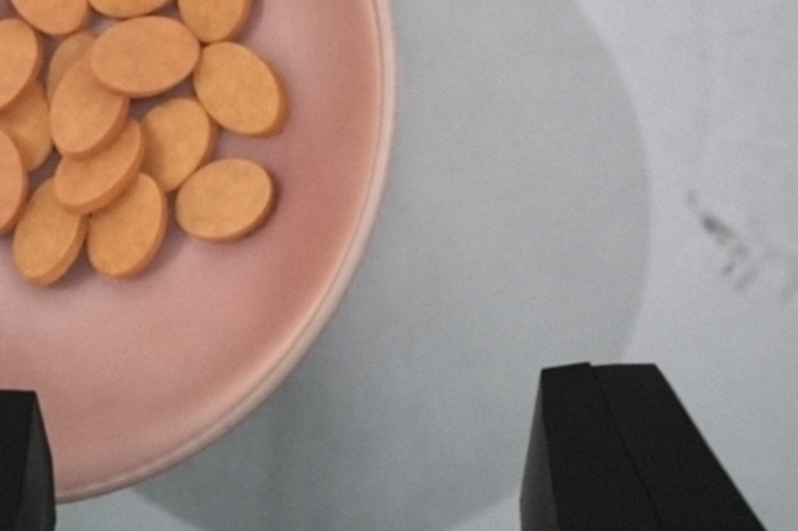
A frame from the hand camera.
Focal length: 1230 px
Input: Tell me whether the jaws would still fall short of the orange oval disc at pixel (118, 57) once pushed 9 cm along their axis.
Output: yes
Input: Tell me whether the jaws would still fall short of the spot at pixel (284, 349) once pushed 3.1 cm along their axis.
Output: yes
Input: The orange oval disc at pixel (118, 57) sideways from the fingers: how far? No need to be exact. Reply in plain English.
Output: The horizontal offset in the image from the tool tip to the orange oval disc at pixel (118, 57) is 4 cm to the left.
